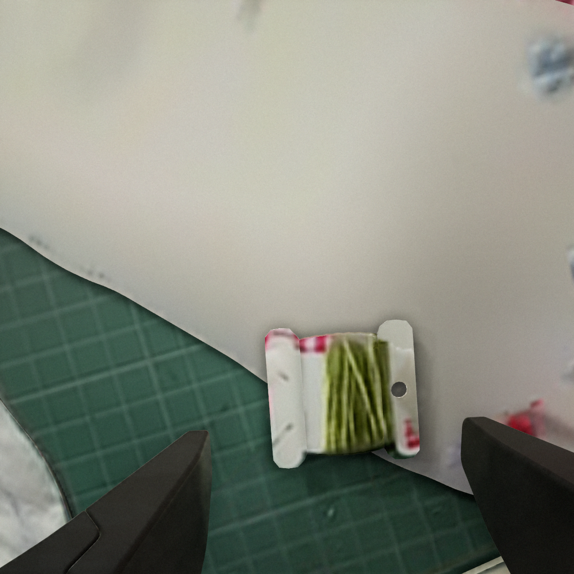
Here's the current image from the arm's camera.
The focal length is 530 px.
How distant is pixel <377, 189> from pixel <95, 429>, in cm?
About 10.1cm, straight-line.

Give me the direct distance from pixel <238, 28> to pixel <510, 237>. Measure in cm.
9.2cm

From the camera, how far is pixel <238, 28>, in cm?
I'd say 14.2cm.

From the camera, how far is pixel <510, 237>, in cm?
Around 14.5cm.

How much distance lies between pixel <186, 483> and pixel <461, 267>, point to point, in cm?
approx 9.6cm

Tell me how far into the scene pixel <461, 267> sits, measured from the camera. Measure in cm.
About 14.5cm.

